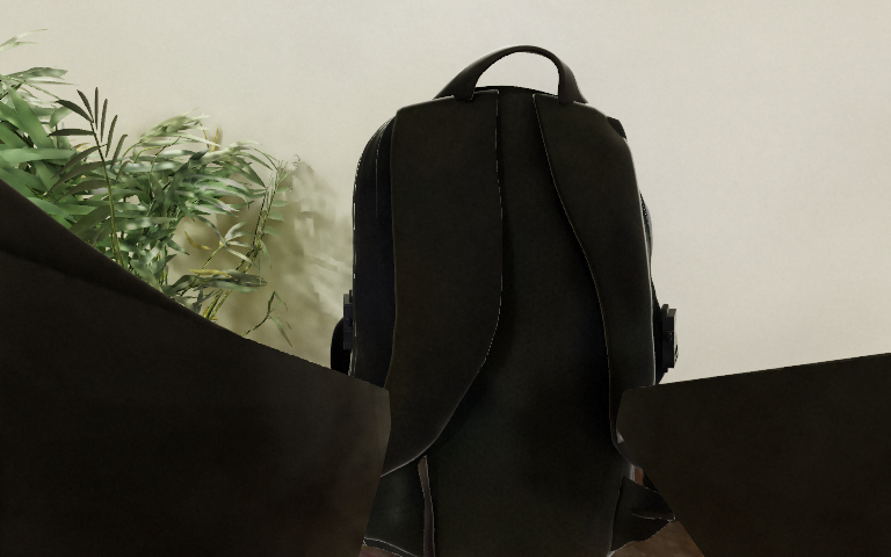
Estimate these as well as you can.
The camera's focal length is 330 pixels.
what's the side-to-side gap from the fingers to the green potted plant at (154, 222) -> left 26.7 centimeters
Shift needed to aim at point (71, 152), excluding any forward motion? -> left 32.9 centimeters / up 6.7 centimeters
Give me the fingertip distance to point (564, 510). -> approx. 30.9 centimeters
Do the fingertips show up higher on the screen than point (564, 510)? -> yes
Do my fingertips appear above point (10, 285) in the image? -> no
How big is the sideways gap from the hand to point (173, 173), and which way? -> left 31.6 centimeters
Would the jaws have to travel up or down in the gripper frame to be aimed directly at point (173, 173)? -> up
